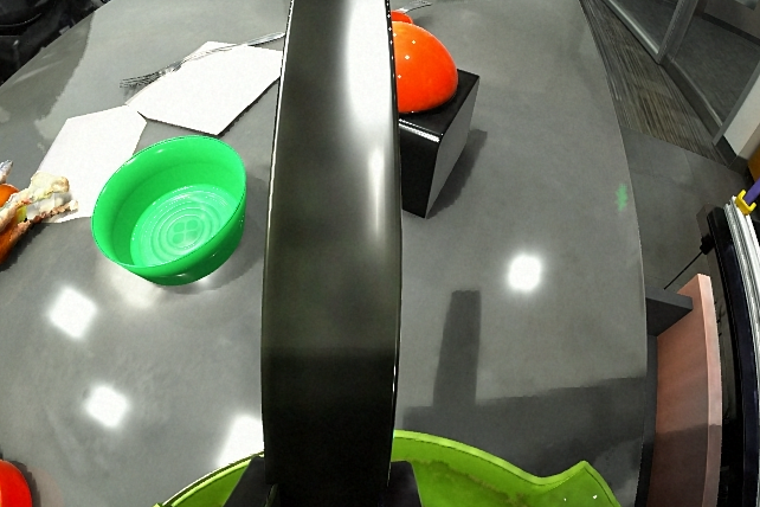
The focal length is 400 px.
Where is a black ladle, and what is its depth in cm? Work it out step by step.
Position in the image: (336, 352)
Edge pixels: (264, 252), (402, 256)
Size in pixels = √((402 − 264)² + (256 − 252)²) = 138 px
Actual size ≈ 2.1 cm
Distance = focal length × actual size ÷ size in pixels = 400 × 2.1 ÷ 138 = 6.1 cm
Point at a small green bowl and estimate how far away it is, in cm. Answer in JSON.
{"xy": [160, 204], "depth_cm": 30.4}
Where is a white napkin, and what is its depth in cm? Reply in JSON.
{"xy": [249, 70], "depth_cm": 42.4}
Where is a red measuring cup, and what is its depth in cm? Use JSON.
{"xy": [2, 495], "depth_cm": 13.2}
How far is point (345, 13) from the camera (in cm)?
6.3
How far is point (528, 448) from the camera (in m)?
0.194
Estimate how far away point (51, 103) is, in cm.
42.7
